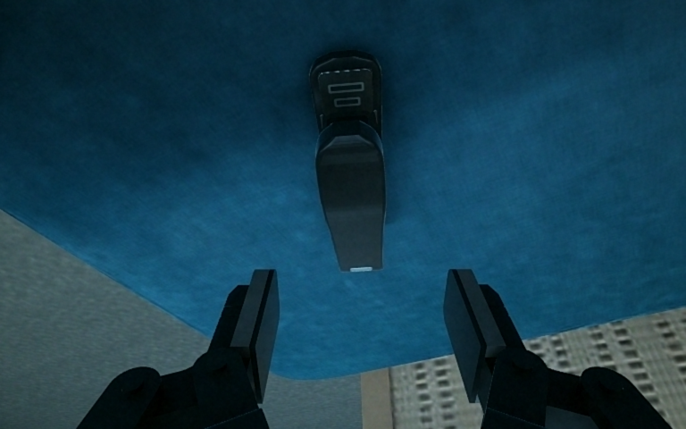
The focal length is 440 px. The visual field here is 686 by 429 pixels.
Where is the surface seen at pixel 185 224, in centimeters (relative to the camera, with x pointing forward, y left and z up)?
(28.2, 10.0, -0.7)

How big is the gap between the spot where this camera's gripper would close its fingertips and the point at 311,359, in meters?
0.313

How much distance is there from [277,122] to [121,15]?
79 millimetres

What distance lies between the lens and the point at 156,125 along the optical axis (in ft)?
0.733

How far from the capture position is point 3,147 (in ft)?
0.765

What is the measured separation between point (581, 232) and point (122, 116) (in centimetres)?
28.2

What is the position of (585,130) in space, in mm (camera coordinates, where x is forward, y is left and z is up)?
(230, -125, 43)

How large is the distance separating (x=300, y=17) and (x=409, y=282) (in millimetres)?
214

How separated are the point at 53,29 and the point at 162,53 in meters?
0.043

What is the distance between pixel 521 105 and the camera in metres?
0.217

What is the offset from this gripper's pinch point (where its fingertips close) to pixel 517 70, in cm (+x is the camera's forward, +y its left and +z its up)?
(5.2, -7.3, 9.3)

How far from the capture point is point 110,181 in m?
0.253

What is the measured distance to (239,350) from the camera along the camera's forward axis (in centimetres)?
11.6

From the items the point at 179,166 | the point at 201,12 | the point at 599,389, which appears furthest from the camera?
the point at 179,166

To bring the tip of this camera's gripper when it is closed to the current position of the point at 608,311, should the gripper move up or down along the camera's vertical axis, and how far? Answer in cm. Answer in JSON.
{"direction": "down", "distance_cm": 5.4}

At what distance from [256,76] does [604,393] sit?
17.6 centimetres

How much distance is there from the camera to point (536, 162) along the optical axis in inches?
9.67

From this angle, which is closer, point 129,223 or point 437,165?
point 437,165

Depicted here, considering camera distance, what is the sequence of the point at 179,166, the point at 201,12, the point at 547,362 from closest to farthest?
1. the point at 201,12
2. the point at 179,166
3. the point at 547,362

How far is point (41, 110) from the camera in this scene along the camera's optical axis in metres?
0.216

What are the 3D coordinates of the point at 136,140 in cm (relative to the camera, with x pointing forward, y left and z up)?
(23.1, 10.7, 3.8)

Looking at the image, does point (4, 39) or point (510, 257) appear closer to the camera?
point (4, 39)

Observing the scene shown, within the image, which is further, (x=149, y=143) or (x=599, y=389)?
(x=149, y=143)

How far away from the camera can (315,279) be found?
33.1 centimetres

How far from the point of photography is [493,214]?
0.912 ft

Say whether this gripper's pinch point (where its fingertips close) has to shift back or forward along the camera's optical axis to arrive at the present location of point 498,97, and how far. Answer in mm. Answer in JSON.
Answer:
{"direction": "forward", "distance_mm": 63}
